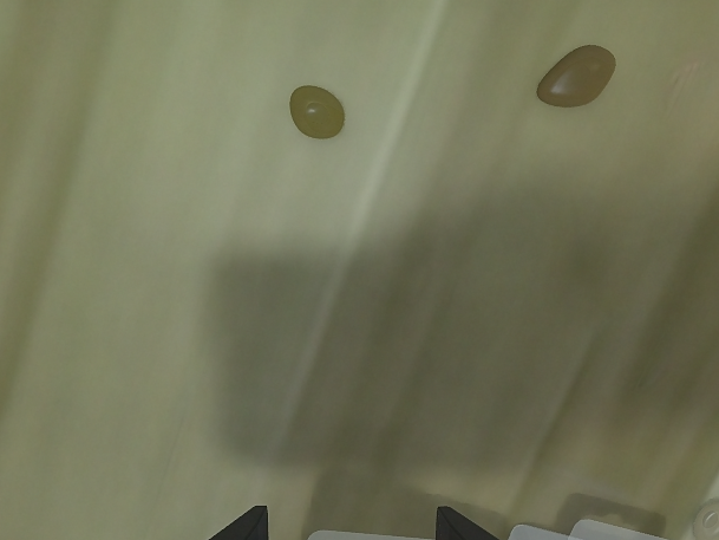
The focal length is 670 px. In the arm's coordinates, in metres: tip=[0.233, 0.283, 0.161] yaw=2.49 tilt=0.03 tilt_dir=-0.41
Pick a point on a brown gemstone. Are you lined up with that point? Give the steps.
Brown gemstone: at (588, 83)
Going straight down, the gripper lands at: (354, 403)
Gap right in the picture ≈ 0.063 m
Gap up in the picture ≈ 0.099 m
Picture right, in the arm's axes = (cos(yaw), sin(yaw)) = (cos(2.49), sin(2.49)) = (-0.795, 0.606)
Picture up, in the arm's axes = (-sin(yaw), cos(yaw)) = (-0.606, -0.795)
Move = gap right × picture right + gap up × picture up = 0.063 × (-0.795, 0.606) + 0.099 × (-0.606, -0.795) = (-0.110, -0.041) m
Target = tip + move = (0.233, 0.283) + (-0.110, -0.041) = (0.123, 0.242) m
Length of the move = √((-0.110)² + (-0.041)²) = 0.117 m
Lined up (within 0.02 m)? 0.117 ≥ 0.02, so no
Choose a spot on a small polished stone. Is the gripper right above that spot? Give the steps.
Small polished stone: at (306, 109)
Going straight down, the gripper lands at: (354, 403)
Gap right in the picture ≈ -0.013 m
Gap up in the picture ≈ 0.092 m
Picture right, in the arm's axes = (cos(yaw), sin(yaw)) = (cos(2.49), sin(2.49)) = (-0.795, 0.606)
Picture up, in the arm's axes = (-sin(yaw), cos(yaw)) = (-0.606, -0.795)
Move = gap right × picture right + gap up × picture up = -0.013 × (-0.795, 0.606) + 0.092 × (-0.606, -0.795) = (-0.045, -0.081) m
Target = tip + move = (0.233, 0.283) + (-0.045, -0.081) = (0.188, 0.202) m
Length of the move = √((-0.045)² + (-0.081)²) = 0.093 m
Lined up (within 0.02 m)? 0.093 ≥ 0.02, so no
